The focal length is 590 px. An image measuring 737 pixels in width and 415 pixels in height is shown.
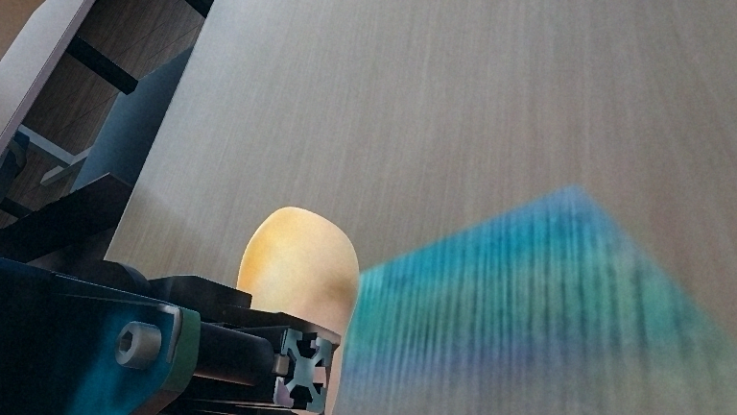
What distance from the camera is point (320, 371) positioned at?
5.21 inches

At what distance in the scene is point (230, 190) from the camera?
35.2cm

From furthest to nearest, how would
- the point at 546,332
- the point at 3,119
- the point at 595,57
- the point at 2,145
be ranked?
the point at 3,119, the point at 2,145, the point at 595,57, the point at 546,332

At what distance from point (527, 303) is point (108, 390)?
0.469 feet

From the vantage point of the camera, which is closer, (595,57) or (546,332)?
(546,332)

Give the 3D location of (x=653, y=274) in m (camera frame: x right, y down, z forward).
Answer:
(0.081, 0.019, 0.168)

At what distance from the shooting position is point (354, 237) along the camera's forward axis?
0.848 feet

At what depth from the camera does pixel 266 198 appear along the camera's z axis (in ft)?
1.056

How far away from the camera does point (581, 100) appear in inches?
8.58

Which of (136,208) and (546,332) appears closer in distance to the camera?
(546,332)

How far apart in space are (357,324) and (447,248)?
46 mm

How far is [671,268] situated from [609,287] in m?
0.017

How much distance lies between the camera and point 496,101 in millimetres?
246

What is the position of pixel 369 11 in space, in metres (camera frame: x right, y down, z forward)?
(0.001, -0.118, 0.358)

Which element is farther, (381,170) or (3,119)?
(3,119)

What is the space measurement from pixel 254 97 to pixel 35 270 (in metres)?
0.318

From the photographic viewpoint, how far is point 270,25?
447 mm

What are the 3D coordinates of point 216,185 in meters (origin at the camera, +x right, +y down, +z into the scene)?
(-0.094, -0.013, 0.367)

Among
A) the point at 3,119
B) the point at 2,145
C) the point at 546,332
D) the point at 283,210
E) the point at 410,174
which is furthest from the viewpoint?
the point at 3,119

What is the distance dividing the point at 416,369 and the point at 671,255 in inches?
3.45

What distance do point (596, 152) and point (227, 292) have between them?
0.146m

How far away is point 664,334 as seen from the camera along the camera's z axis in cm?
15.8

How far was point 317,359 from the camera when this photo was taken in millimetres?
85
